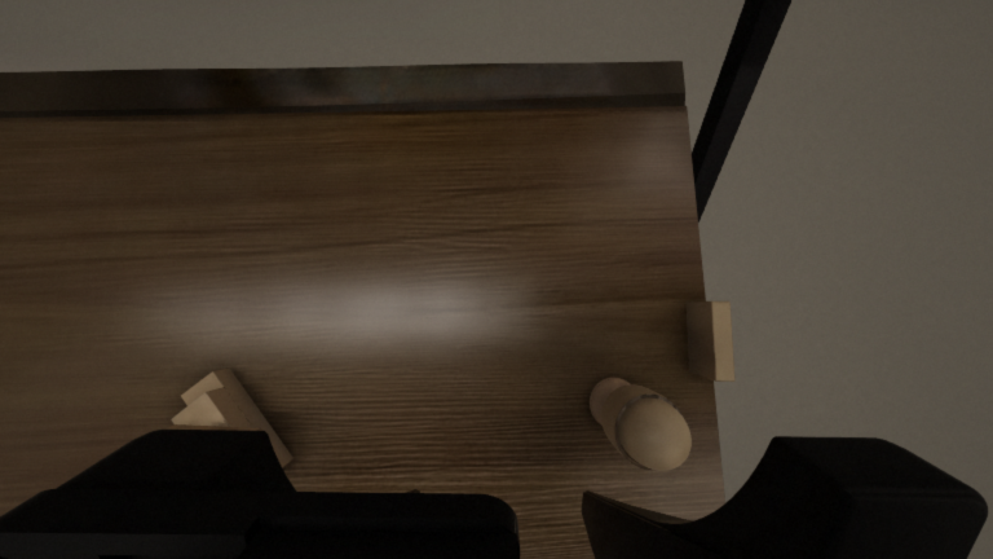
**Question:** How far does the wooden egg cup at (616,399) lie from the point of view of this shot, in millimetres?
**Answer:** about 203 millimetres

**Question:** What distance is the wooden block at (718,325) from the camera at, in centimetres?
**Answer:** about 22.7 centimetres

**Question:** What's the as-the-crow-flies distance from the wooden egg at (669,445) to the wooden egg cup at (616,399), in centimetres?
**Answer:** about 4.0 centimetres

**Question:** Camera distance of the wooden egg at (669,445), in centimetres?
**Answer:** about 17.0 centimetres

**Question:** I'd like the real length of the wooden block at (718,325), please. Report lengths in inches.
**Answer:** about 2.4 inches

